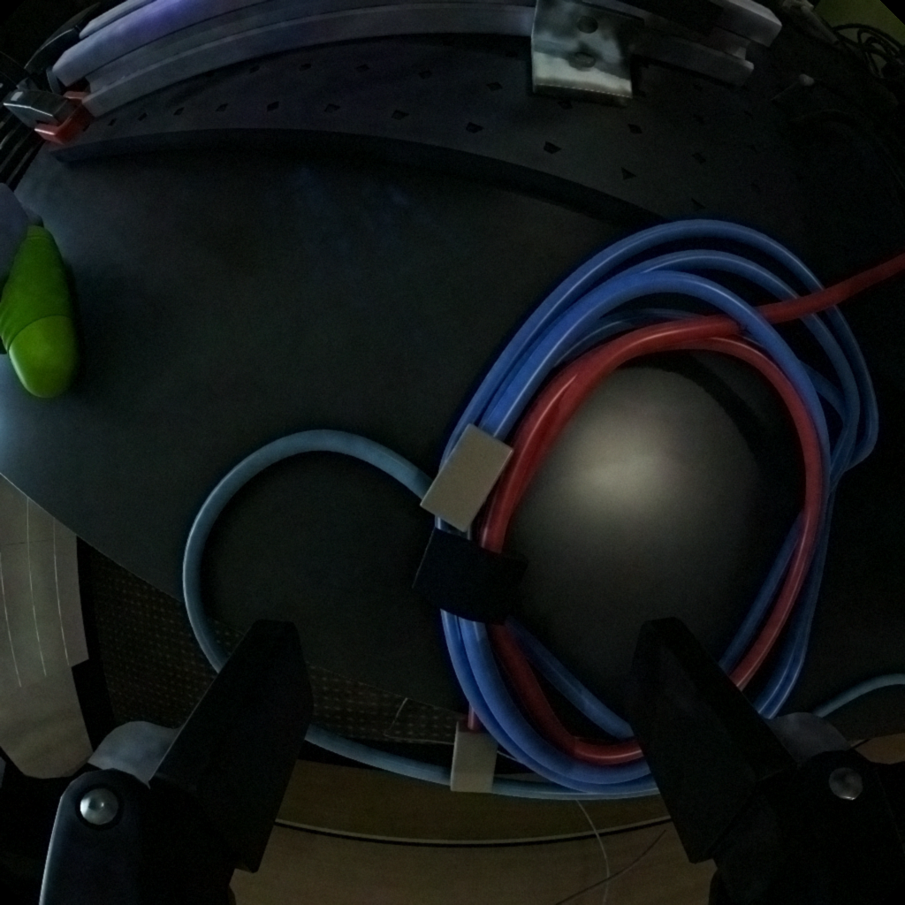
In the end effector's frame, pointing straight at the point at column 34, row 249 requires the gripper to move up.
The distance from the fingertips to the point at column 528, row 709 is 4 centimeters.
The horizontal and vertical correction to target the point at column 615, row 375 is 4 centimeters right and 5 centimeters up.
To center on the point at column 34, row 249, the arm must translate left.
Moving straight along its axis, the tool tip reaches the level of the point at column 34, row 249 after 4 centimeters.
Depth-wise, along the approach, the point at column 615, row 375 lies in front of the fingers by 6 centimeters.
